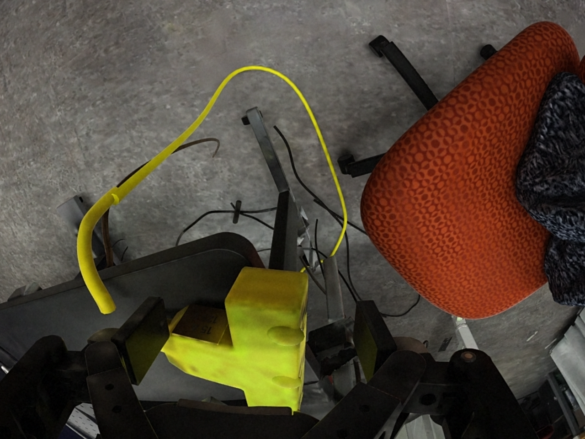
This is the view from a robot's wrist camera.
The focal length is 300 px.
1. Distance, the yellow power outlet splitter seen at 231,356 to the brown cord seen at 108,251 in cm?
13.9
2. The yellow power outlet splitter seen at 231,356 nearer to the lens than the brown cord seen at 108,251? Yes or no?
yes
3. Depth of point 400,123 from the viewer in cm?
83.3
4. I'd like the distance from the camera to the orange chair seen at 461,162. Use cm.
37.3
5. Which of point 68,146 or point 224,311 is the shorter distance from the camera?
point 224,311
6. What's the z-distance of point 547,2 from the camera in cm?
54.9
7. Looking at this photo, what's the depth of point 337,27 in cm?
69.9
